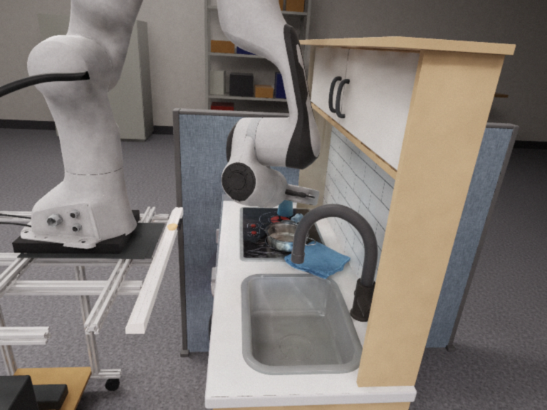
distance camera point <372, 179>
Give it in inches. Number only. 27.2
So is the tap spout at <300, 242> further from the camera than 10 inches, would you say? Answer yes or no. Yes.
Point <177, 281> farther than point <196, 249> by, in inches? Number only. 22.6
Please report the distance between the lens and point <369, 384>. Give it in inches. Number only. 20.2
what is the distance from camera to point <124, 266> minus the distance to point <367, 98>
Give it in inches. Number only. 8.0
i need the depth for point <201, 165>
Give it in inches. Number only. 44.3
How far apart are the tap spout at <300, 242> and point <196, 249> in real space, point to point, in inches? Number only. 26.1
